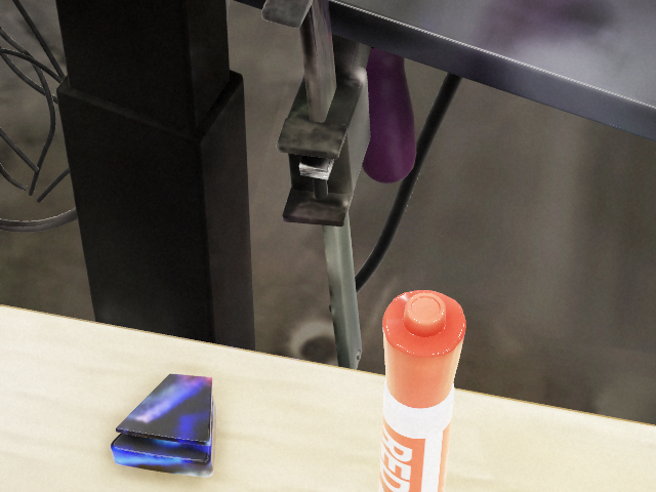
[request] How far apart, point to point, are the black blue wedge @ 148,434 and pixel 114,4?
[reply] 352 mm
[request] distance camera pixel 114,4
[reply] 800 mm
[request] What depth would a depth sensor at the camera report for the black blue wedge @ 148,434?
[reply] 492 mm
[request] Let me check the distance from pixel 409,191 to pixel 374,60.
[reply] 305 mm
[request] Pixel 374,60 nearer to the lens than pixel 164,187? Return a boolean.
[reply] True
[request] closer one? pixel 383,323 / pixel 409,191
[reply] Pixel 383,323
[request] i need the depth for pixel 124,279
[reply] 970 mm
